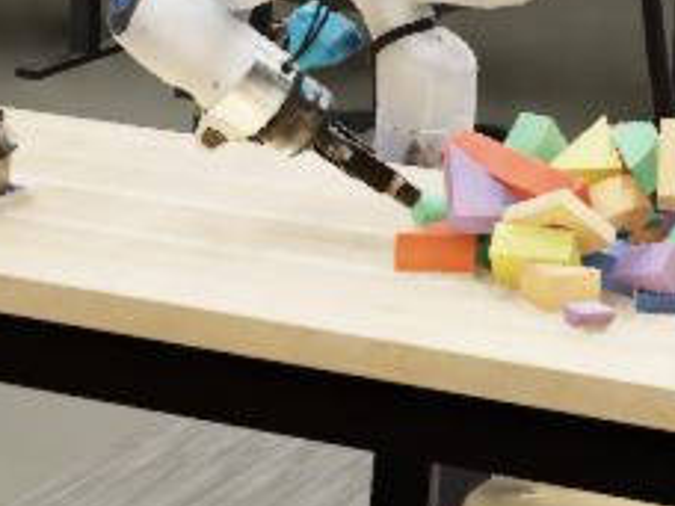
Please tell me the depth of the spot at pixel [412, 190] as seen from the camera. Answer in a sentence. The camera is separated from the spot at pixel [412, 190] by 2.86 metres.
Depth reading at the spot at pixel [226, 279]? Answer in a sentence. The spot at pixel [226, 279] lies at roughly 2.71 metres from the camera.
What's the z-distance of the yellow block at pixel [507, 250] from the camera? Answer in a sentence. Seen from the camera, the yellow block at pixel [507, 250] lies at a depth of 2.68 metres.
Find the depth of the spot at pixel [617, 137]. Answer in a sentence. The range from the camera to the spot at pixel [617, 137] is 2.77 metres.
What's the camera depth reading for the spot at pixel [149, 276]? Answer in a sentence. The depth of the spot at pixel [149, 276] is 2.71 metres.
